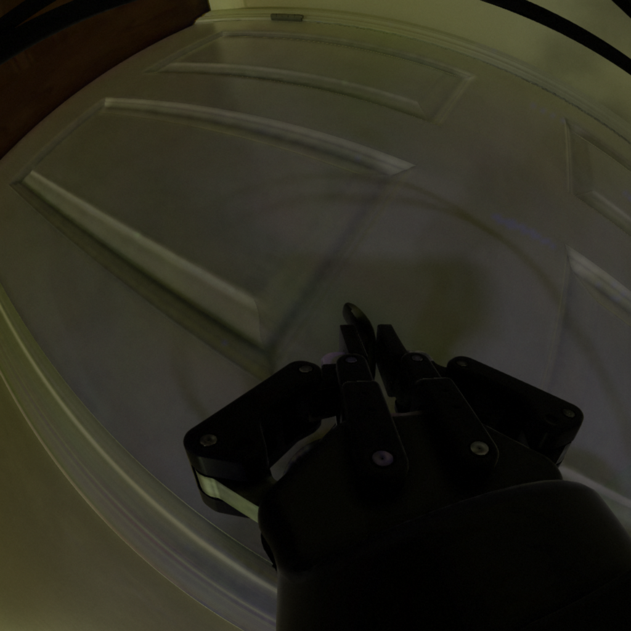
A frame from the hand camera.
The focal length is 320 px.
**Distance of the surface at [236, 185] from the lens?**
~286 millimetres

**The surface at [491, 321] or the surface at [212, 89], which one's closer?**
the surface at [491, 321]

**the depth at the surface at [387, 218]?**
~262 millimetres

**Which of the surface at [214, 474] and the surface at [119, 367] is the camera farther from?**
the surface at [119, 367]

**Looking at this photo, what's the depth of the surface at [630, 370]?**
~194 millimetres

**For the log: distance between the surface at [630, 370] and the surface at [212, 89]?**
~623 millimetres

